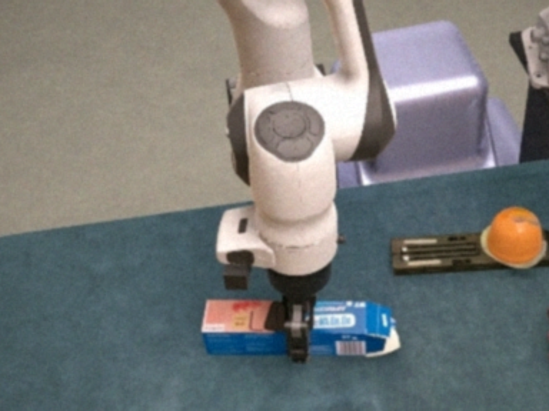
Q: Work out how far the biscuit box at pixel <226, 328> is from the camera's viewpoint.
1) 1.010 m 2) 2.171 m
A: 1)
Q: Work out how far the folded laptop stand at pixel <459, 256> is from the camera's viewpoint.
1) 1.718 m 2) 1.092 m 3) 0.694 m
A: 2)
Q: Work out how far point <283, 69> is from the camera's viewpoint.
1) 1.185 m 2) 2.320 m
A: 1)
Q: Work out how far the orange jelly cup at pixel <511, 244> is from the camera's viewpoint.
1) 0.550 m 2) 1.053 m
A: 2)
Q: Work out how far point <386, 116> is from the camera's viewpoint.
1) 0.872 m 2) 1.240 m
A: 1)
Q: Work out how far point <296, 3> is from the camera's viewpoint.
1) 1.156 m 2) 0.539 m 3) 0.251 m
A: 1)
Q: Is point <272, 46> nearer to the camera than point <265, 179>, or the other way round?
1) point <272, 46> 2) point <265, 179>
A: 2)
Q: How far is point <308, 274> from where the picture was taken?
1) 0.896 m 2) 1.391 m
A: 1)
